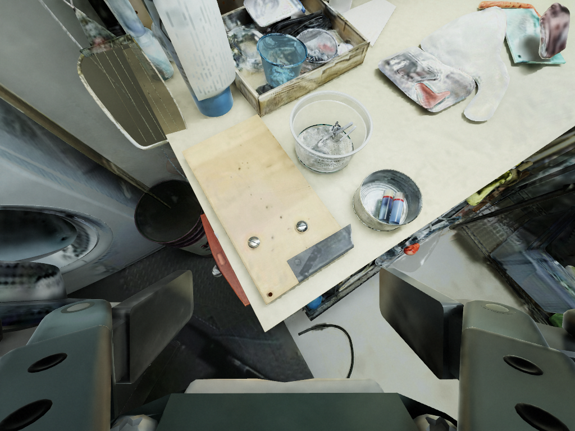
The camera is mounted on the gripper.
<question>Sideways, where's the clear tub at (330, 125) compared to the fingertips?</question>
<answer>right 0.075 meters</answer>
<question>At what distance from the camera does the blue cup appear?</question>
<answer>0.372 meters</answer>
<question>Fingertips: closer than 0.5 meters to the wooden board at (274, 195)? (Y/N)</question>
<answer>Y</answer>
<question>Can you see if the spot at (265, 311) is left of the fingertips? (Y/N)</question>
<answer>Y</answer>
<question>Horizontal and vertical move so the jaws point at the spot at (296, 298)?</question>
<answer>right 0.012 meters, down 0.080 meters</answer>
